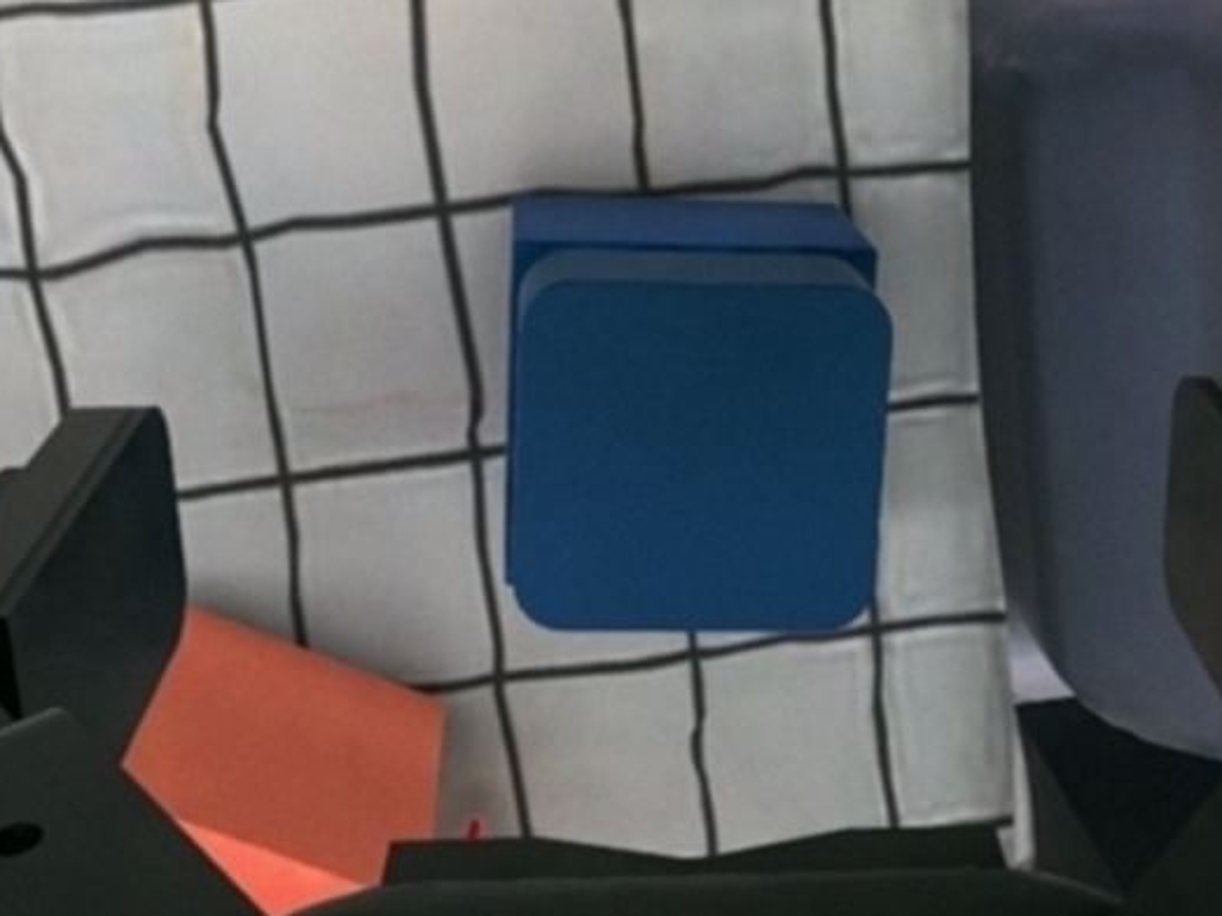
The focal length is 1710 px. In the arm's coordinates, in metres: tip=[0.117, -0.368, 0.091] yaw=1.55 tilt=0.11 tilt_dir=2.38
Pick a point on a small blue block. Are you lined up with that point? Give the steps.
Small blue block: pixel (704, 328)
Where the gripper would land: (587, 142)
Error right in the picture: about 0.014 m
Error up in the picture: about -0.020 m
Picture right, in the arm's axes = (cos(yaw), sin(yaw)) = (cos(1.55), sin(1.55)) = (0.021, 1.000)
Picture up, in the arm's axes = (-sin(yaw), cos(yaw)) = (-1.000, 0.021)
Move = error right * picture right + error up * picture up = 0.014 * (0.021, 1.000) + (-0.020) * (-1.000, 0.021) = (0.020, 0.014) m
Target = tip + move = (0.117, -0.368) + (0.020, 0.014) = (0.137, -0.354) m
Length of the move = sqrt(0.020^2 + 0.014^2) = 0.024 m
Lined up (within 0.02 m)? 0.024 >= 0.02, so no
